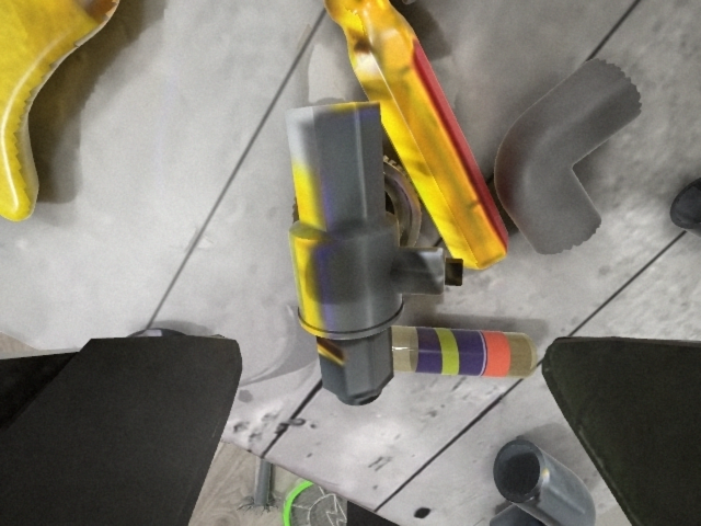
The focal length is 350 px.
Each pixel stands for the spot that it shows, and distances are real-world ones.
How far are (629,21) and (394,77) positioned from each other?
96 millimetres

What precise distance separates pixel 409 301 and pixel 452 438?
0.102 metres

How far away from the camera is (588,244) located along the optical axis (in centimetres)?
16.8

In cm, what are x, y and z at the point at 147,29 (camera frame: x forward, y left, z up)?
(13.7, 7.9, 9.1)

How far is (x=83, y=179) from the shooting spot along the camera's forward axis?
15.9cm

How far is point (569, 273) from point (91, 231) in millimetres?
235

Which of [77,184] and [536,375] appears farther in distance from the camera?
[536,375]

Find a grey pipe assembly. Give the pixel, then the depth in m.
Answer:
(337,305), 0.116 m

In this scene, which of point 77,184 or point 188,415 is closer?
point 188,415

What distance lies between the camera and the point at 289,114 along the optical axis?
0.106 metres

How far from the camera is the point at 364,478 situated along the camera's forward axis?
0.232 m

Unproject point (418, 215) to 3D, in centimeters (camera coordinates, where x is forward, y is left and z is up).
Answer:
(14.7, -2.9, 2.0)

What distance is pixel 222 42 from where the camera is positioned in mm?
138

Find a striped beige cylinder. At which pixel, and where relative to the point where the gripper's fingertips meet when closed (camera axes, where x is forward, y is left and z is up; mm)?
(439, 342), offset (77, -33, -20)

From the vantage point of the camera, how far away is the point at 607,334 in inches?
7.37

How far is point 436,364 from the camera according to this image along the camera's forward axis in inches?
6.61

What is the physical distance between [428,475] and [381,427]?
0.052 m

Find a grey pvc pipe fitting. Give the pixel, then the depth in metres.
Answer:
(555,210), 0.133 metres

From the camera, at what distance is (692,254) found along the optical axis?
0.556ft

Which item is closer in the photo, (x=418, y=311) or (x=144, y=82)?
(x=144, y=82)
